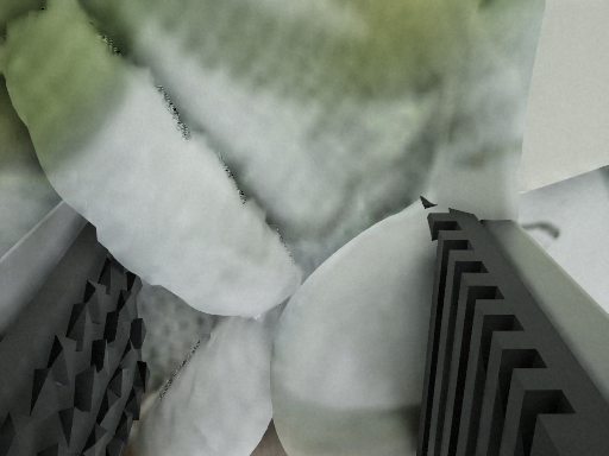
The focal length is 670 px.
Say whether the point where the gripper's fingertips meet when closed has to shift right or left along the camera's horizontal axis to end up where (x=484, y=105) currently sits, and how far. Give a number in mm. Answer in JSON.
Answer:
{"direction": "right", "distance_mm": 19}

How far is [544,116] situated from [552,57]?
0.049 ft

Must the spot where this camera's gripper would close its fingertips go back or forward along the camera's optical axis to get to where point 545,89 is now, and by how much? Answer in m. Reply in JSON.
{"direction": "forward", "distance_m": 0.099}

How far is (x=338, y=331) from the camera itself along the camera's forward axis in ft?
0.195

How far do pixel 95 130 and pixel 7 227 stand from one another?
2.4cm

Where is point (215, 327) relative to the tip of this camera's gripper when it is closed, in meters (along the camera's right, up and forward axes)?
(-0.007, -0.003, 0.001)

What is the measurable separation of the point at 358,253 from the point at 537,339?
2.3 cm

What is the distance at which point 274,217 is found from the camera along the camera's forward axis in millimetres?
66

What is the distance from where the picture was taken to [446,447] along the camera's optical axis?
0.053 metres

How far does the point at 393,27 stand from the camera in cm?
6.0

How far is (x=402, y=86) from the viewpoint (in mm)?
62

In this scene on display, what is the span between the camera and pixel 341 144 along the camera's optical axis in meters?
0.064

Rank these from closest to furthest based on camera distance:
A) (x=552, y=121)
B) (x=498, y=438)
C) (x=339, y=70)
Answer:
1. (x=498, y=438)
2. (x=339, y=70)
3. (x=552, y=121)

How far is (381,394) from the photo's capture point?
6.2cm

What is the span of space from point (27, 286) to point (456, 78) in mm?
40

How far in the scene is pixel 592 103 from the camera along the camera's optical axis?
171 mm

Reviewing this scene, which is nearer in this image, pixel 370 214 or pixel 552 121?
pixel 370 214

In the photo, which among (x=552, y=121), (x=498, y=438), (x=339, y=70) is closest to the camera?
(x=498, y=438)

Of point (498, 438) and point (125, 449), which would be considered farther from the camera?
point (125, 449)

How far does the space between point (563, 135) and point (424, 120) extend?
0.411 feet

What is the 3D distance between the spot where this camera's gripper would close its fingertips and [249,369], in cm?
0.9

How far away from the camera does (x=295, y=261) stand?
0.222 ft

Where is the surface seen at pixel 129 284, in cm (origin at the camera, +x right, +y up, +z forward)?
(-1.7, -0.5, 6.5)

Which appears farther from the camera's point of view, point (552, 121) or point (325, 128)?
point (552, 121)

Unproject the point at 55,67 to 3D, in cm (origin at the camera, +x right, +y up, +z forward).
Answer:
(-1.9, 1.2, 5.1)

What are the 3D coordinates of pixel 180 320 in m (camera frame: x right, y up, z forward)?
(-0.013, -0.010, 0.071)

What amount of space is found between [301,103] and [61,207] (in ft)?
0.078
